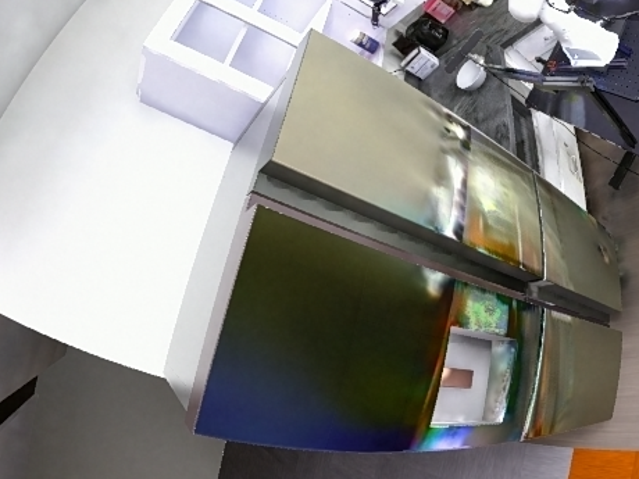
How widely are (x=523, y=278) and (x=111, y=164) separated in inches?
56.91

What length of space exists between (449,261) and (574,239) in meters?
0.680

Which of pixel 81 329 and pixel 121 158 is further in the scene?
pixel 121 158

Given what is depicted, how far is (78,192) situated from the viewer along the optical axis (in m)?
1.161

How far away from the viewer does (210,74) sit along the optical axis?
1094mm

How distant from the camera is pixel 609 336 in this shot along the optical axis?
122.6 centimetres

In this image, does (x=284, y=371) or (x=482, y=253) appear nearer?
(x=284, y=371)

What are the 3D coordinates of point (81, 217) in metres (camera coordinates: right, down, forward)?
(-0.832, -0.048, 1.155)

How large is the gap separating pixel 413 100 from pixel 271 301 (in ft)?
2.092

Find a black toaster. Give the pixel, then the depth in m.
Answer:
(428, 36), 1.908 m

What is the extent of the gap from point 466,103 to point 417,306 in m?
1.260

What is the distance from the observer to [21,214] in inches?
41.11

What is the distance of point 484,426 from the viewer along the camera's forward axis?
2.701 feet

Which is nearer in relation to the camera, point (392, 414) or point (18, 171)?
point (392, 414)

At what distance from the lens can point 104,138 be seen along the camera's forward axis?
1234mm

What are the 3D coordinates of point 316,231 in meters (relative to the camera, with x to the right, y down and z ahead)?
(-0.006, -0.015, 0.686)

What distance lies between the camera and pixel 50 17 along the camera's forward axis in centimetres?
102.5

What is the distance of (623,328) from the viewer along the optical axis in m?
1.375
